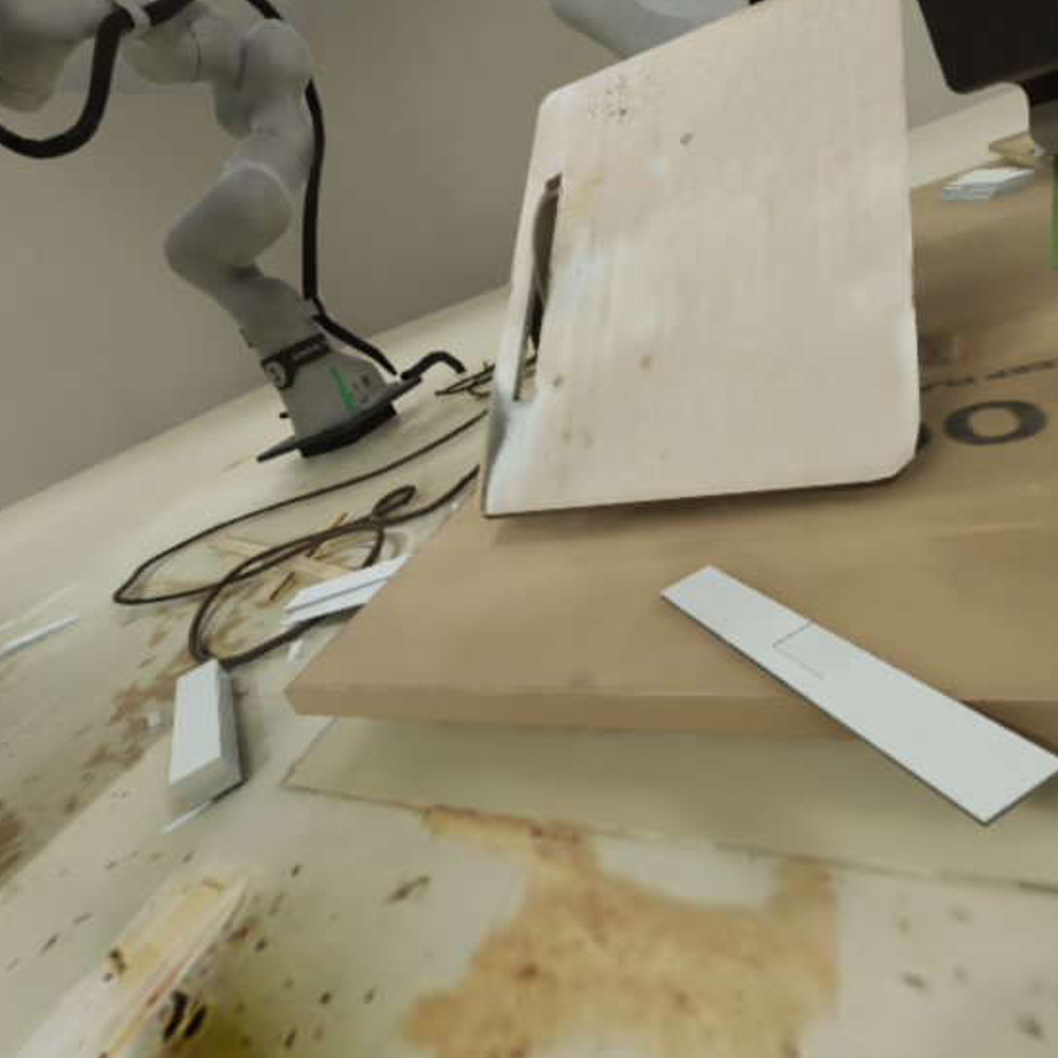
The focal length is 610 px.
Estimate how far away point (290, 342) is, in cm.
98.1
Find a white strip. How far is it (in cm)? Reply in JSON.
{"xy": [964, 777], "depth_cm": 14.4}
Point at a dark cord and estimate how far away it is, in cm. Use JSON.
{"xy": [370, 559], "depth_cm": 49.2}
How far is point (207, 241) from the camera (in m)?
0.922
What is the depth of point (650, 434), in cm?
32.2
